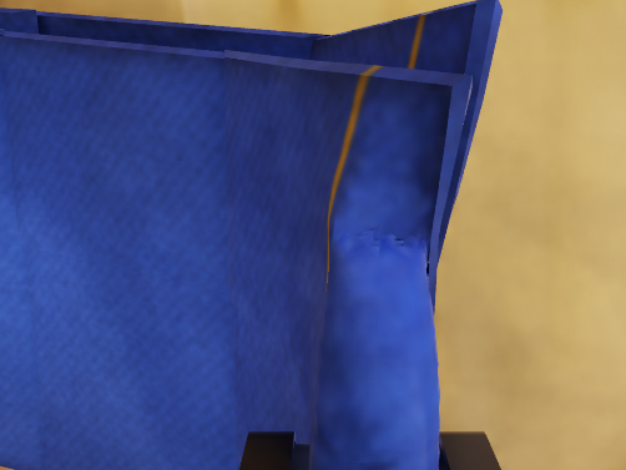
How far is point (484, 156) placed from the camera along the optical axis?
231mm

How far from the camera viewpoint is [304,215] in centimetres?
9.6

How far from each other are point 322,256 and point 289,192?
24mm

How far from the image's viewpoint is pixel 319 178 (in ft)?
0.28

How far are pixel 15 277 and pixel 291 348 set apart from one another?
0.11m

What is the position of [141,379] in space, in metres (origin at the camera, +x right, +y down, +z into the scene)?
(-0.043, 0.036, 0.166)

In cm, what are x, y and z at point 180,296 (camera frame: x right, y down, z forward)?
(-3.0, 1.4, 15.2)

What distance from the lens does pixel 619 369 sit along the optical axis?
24.7cm

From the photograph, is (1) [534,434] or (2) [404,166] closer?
(2) [404,166]

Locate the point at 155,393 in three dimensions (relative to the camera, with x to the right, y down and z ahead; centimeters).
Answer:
(-3.9, 3.9, 16.4)

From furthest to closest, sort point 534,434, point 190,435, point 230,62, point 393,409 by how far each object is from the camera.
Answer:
point 534,434 → point 190,435 → point 230,62 → point 393,409

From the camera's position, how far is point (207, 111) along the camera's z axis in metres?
0.14

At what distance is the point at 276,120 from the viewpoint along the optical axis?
109 mm

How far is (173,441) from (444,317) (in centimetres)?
11.9

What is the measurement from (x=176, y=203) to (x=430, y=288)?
90 millimetres

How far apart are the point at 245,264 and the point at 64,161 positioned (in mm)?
64

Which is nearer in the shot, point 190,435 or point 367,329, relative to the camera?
point 367,329

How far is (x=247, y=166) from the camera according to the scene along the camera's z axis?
0.408ft

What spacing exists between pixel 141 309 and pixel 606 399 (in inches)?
7.25

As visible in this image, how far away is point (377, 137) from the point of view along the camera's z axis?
0.07m

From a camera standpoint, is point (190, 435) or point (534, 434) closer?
point (190, 435)

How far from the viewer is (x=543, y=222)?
235mm

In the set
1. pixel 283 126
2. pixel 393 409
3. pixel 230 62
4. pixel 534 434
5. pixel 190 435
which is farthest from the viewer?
pixel 534 434
